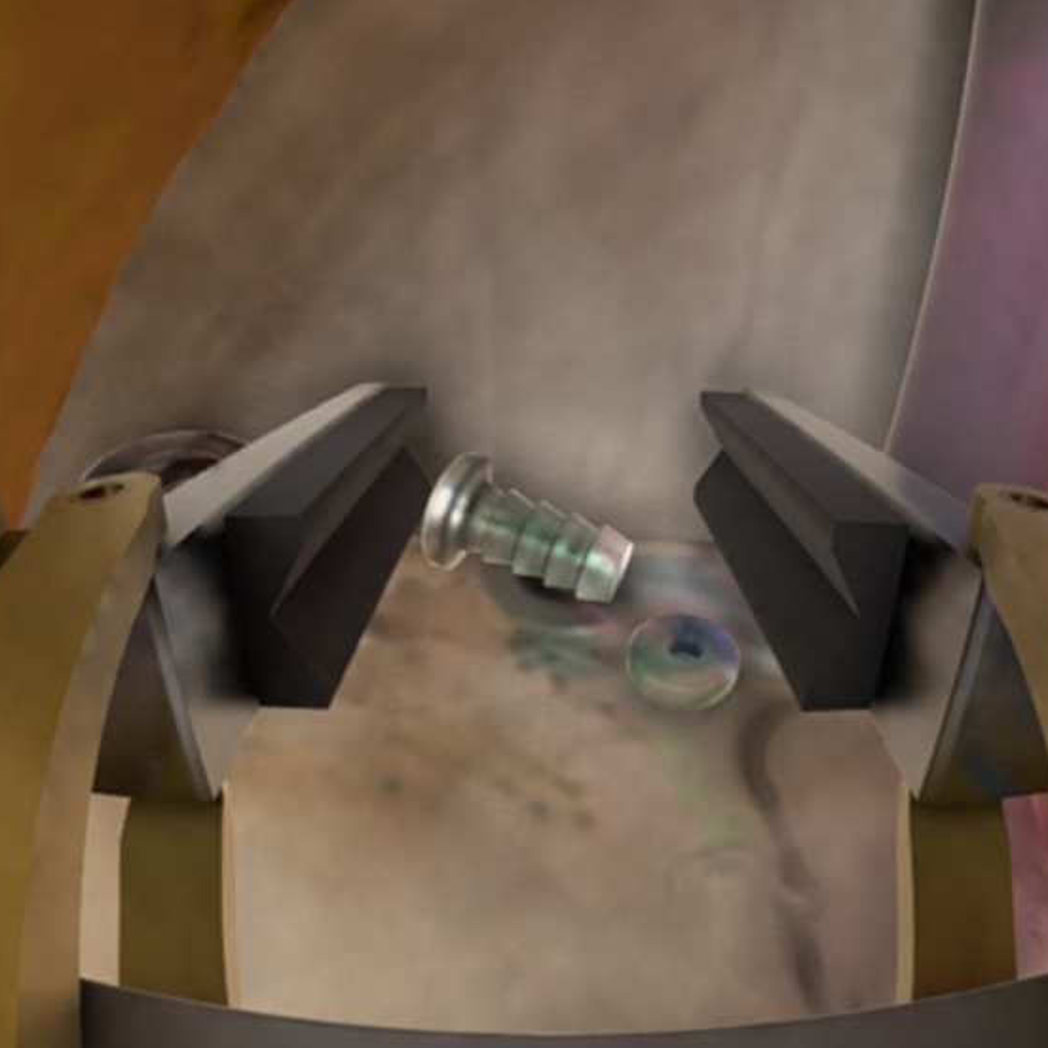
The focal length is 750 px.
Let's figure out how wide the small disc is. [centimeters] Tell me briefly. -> 1.8cm, roughly.
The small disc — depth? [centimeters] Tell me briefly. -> Roughly 12.0cm from the viewpoint.
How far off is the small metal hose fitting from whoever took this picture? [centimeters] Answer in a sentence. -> I'd say 12.8cm.
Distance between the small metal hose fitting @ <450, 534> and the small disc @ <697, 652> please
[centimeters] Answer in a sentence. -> It's about 4.7cm.
